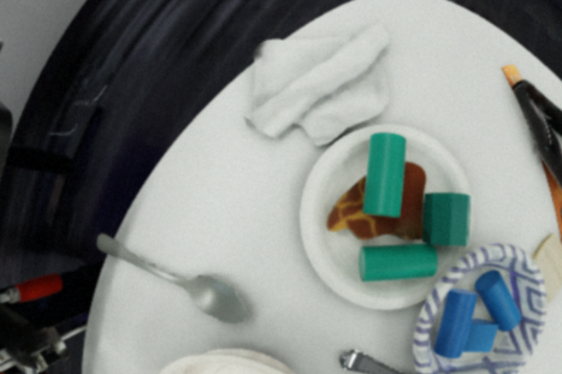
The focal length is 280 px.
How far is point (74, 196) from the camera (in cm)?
96.9
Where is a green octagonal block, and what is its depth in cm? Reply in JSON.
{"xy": [442, 220], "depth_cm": 19.4}
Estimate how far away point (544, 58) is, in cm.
98.9
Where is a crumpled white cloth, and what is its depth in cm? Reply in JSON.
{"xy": [277, 94], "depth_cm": 22.5}
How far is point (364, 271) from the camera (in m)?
0.205
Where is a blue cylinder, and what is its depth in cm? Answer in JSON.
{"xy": [494, 291], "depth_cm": 20.2}
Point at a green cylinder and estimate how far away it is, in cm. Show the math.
Position in the image: (388, 167)
Edge pixels: (367, 172), (404, 176)
Apparent span = √((404 − 367)² + (176 − 172)²) = 37 px
Real span ≈ 2.7 cm
Depth = focal length × real span ÷ apparent span = 280 × 2.7 ÷ 37 = 20.4 cm
